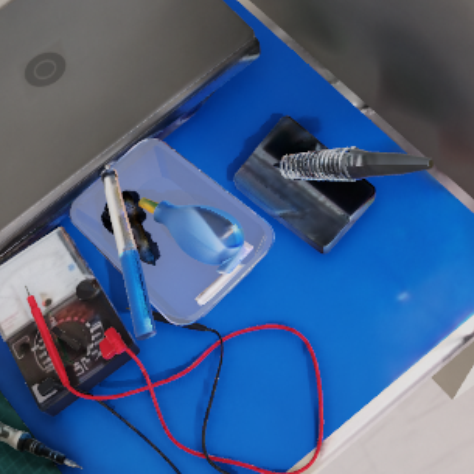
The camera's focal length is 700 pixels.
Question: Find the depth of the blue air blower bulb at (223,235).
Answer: 61.2 cm.

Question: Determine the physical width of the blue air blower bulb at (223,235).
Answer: 4.5 cm.

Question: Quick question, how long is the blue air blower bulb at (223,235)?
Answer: 9.3 cm.

